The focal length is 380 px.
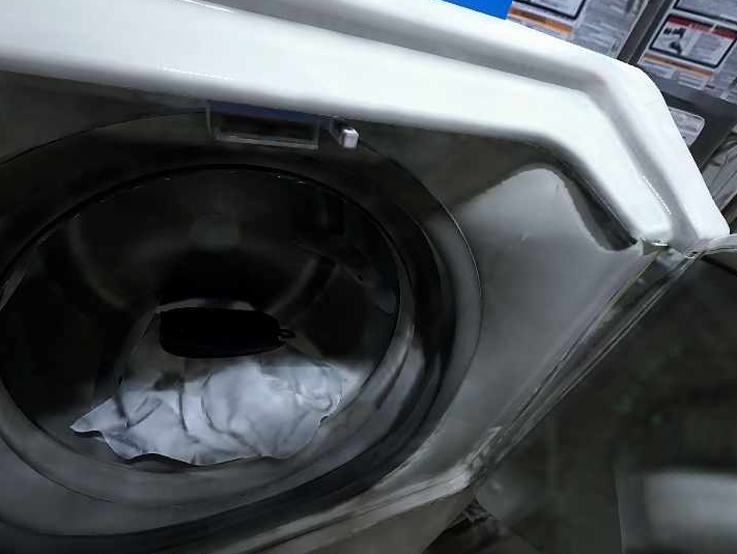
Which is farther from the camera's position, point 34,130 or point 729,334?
point 729,334

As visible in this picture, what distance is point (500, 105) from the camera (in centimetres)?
25.2

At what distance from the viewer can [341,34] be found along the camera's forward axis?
20.8cm

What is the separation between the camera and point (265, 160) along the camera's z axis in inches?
12.40

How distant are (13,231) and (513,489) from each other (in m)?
0.53

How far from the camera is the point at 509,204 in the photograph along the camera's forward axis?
313mm

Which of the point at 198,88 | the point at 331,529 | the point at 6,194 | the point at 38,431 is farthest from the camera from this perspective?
the point at 331,529

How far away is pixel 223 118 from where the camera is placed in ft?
0.66

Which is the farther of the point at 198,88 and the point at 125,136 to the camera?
the point at 125,136

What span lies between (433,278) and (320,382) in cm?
24.5

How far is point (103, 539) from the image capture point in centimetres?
38.8

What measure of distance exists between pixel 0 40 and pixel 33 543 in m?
0.41

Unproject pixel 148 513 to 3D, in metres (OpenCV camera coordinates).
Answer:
(-0.241, 0.259, 0.432)

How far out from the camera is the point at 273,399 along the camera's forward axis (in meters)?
0.51

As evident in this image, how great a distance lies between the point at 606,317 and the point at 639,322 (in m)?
0.04

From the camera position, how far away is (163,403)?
1.654ft

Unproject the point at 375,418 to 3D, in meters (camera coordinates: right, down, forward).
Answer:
(0.011, 0.193, 0.525)

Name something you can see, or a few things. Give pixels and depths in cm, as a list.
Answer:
- white laundry (250, 412): 49.0 cm
